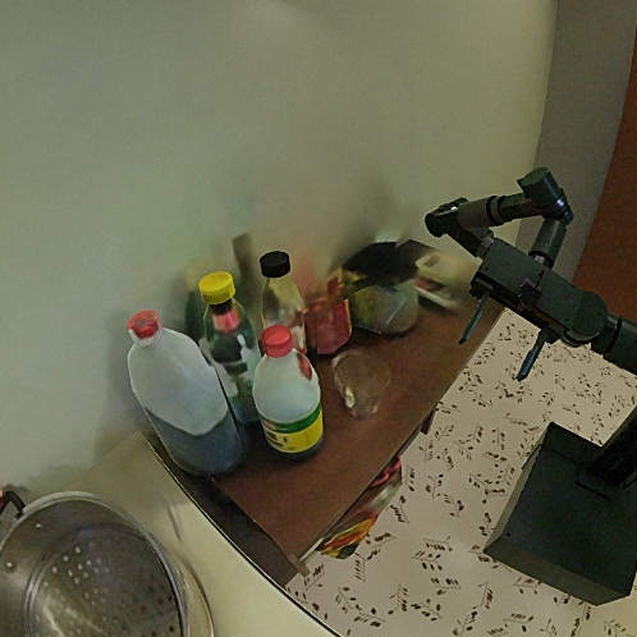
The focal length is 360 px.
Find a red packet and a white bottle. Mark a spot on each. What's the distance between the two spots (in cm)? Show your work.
Red packet: at (328, 333), depth: about 63.7 cm
White bottle: at (299, 432), depth: about 45.2 cm
Difference in the image plane: about 13.4 cm
Depth difference = 63.7 - 45.2 = 18.5 cm
Straight-line distance = sqrt(difference in the image plane^2 + depth difference^2) = sqrt(13.4^2 + 18.5^2) = 22.8 cm
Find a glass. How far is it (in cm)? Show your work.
Position in the image: (351, 381)
Edge pixels: (334, 381), (391, 381)
Apparent size = 391 - 334 = 57 px
Actual size: about 9.1 cm
Depth = focal length * actual size / apparent size = 360 * 9.1 / 57 = 57.5 cm
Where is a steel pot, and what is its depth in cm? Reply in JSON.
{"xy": [134, 618], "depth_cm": 28.0}
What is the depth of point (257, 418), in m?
0.526
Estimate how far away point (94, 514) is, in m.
0.340
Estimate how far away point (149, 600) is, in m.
0.303
